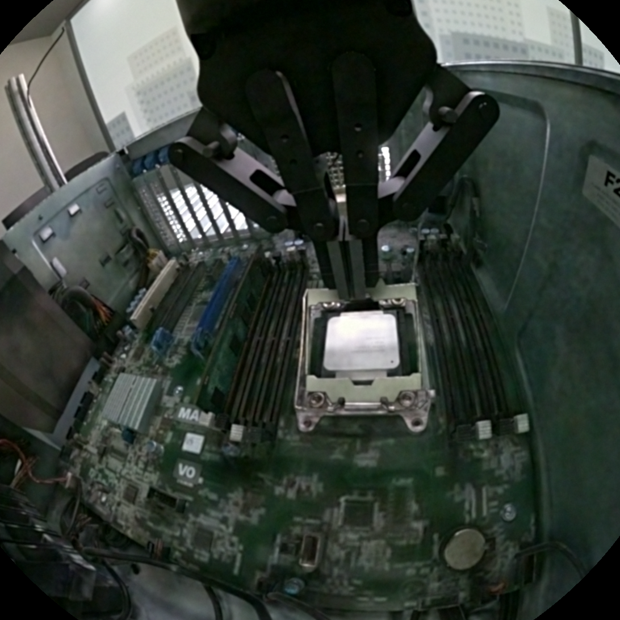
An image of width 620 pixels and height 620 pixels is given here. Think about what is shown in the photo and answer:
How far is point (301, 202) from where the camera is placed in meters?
0.096

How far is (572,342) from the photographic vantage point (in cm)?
7.1

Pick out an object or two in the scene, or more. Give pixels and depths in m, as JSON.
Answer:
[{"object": "ram stick", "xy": [250, 285], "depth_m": 0.184}]

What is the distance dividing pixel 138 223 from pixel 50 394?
20.7 cm

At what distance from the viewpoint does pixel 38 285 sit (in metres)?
0.126

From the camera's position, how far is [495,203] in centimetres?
13.5

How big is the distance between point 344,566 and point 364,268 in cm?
13.9

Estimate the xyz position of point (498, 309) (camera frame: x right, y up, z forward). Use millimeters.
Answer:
(123, -1, 146)

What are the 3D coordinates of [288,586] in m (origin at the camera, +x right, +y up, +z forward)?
(-0.008, -0.117, 0.071)

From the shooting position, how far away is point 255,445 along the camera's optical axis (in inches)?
5.13

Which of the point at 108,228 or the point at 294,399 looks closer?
the point at 294,399

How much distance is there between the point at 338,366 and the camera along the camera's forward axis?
145mm

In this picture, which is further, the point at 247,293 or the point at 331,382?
the point at 247,293

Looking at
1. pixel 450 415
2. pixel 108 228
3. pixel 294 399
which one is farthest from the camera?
pixel 108 228

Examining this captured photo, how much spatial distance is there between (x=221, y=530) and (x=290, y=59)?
0.643 ft

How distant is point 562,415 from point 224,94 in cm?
18.0

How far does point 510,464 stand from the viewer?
9.1 centimetres

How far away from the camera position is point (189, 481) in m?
0.119
